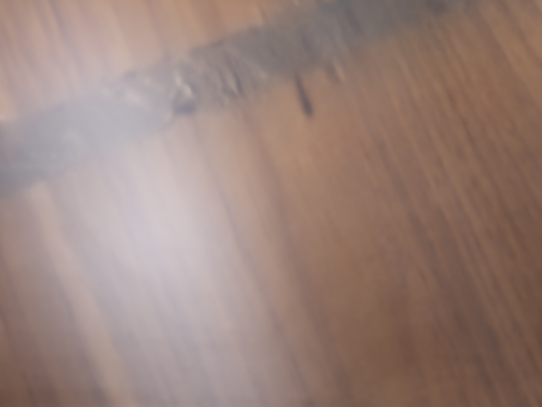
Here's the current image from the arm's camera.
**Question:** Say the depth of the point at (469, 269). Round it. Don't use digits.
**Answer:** Eighteen centimetres

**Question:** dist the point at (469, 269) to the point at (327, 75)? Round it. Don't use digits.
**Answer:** Seven centimetres

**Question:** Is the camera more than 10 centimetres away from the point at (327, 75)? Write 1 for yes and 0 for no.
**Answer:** 1

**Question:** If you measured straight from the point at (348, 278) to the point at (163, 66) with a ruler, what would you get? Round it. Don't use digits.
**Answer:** Eight centimetres

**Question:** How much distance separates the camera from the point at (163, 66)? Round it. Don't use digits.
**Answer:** Eighteen centimetres

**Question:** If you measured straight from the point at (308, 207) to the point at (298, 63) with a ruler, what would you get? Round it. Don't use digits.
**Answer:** Four centimetres

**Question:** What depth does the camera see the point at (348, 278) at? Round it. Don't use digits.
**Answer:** Eighteen centimetres

